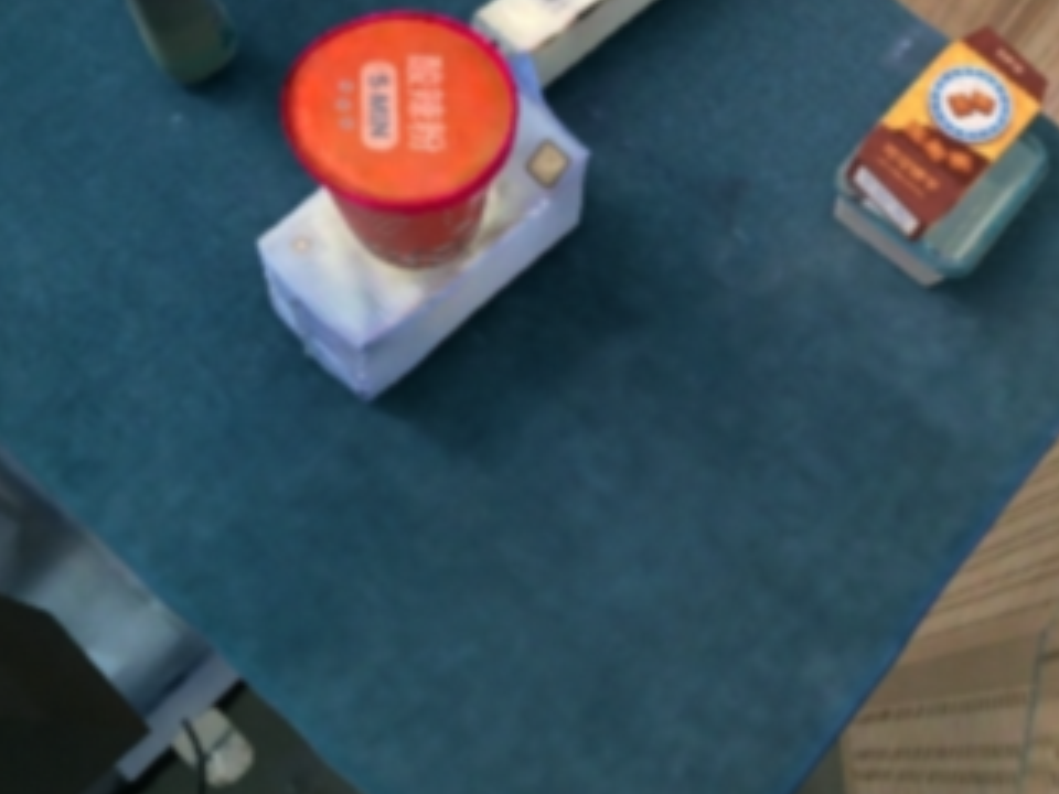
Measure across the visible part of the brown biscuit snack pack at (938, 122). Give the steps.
Real size ≈ 7.7 cm
Edge pixels: (906, 93), (989, 168)
Apparent size = √((989 − 906)² + (168 − 93)²) = 112 px
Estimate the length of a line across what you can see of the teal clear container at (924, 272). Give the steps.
Real size ≈ 8.7 cm
Edge pixels: (837, 207), (932, 281)
Apparent size = √((932 − 837)² + (281 − 207)²) = 120 px
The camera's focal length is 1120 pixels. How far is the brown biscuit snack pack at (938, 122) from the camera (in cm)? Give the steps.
Depth = focal length × real size / apparent size = 1120 × 7.7 / 112 = 77.0 cm
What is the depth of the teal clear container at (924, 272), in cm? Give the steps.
Depth = focal length × real size / apparent size = 1120 × 8.7 / 120 = 81.2 cm
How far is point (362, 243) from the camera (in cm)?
66.9
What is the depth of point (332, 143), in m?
0.576
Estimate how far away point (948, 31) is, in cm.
166.9
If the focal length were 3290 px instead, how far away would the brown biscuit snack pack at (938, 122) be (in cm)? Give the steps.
Depth = focal length × real size / apparent size = 3290 × 7.7 / 112 = 226.2 cm
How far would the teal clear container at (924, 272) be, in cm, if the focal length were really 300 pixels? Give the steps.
Depth = focal length × real size / apparent size = 300 × 8.7 / 120 = 21.8 cm
